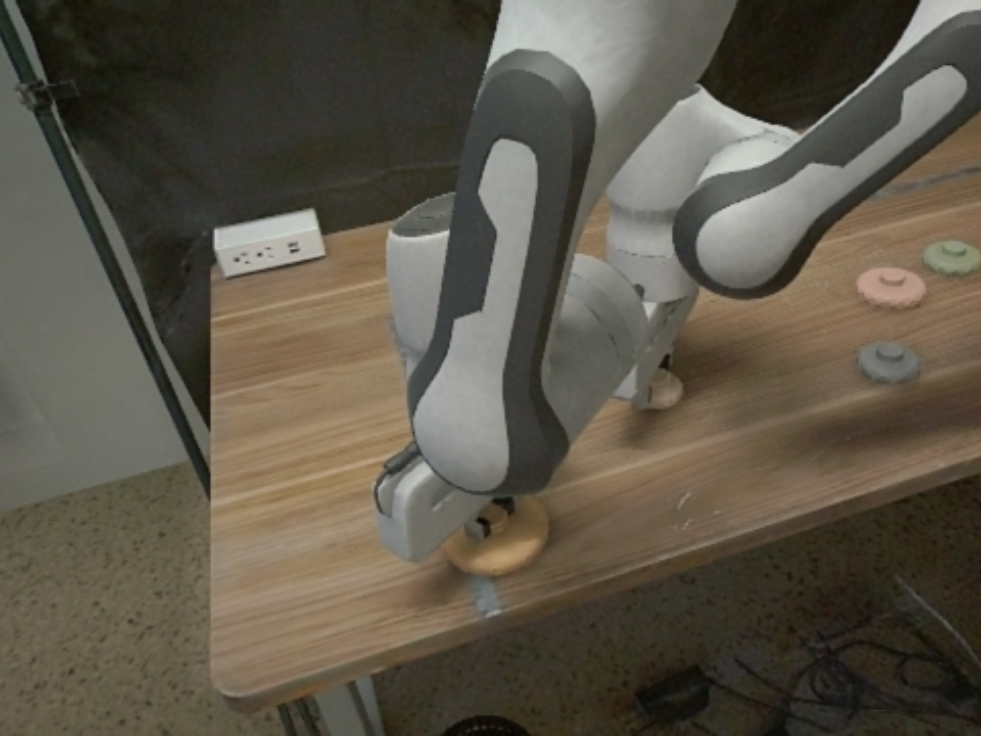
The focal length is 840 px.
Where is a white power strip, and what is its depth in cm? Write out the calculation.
Position in the image: (305, 240)
Edge pixels: (216, 255), (320, 232)
Size in pixels = √((320 - 216)² + (255 - 232)²) = 107 px
True size ≈ 13.8 cm
Depth = focal length × true size / size in pixels = 840 × 13.8 / 107 = 108.3 cm
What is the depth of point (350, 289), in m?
1.095
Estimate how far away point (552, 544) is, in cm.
72.0
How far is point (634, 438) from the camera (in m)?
0.819
